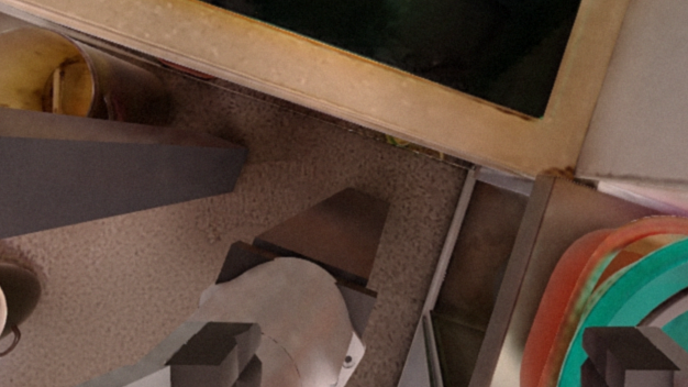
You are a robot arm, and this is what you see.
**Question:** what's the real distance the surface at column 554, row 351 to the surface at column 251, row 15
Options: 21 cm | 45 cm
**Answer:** 45 cm

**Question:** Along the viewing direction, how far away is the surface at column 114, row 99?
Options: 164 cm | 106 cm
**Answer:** 106 cm

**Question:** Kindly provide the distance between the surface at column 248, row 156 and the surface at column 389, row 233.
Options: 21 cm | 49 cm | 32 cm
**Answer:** 49 cm

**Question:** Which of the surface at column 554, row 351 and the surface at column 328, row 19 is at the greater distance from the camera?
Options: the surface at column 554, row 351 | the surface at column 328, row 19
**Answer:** the surface at column 328, row 19

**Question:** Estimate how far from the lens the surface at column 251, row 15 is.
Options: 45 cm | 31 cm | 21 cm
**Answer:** 45 cm

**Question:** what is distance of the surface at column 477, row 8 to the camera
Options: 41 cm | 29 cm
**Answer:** 41 cm

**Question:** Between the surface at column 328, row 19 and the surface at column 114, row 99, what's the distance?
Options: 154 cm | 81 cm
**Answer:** 81 cm

